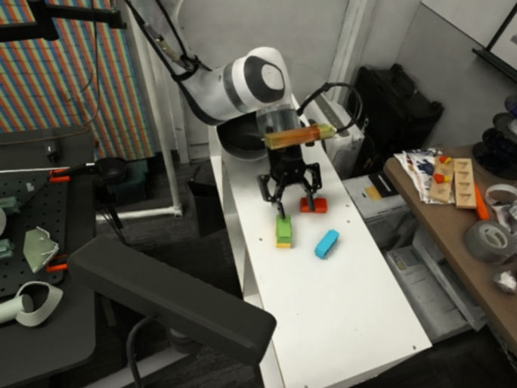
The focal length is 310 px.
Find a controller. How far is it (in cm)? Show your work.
Position in the image: (24, 305)
Endpoints: (18, 291), (43, 321)
Apparent size = √((43 - 18)² + (321 - 291)²) = 39 px
Physical size ≈ 6.7 cm
Distance from the camera = focal length × physical size / apparent size = 310 × 6.7 / 39 = 53.3 cm
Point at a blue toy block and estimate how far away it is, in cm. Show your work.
Position in the image: (328, 242)
Endpoints: (316, 255), (335, 231)
Apparent size = √((335 - 316)² + (255 - 231)²) = 31 px
Physical size ≈ 7.0 cm
Distance from the camera = focal length × physical size / apparent size = 310 × 7.0 / 31 = 70.0 cm
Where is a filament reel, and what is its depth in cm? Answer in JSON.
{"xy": [488, 156], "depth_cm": 113.9}
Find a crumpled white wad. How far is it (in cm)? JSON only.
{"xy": [503, 281], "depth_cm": 78.1}
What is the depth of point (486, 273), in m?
0.817
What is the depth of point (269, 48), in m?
0.622
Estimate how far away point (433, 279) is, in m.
1.371
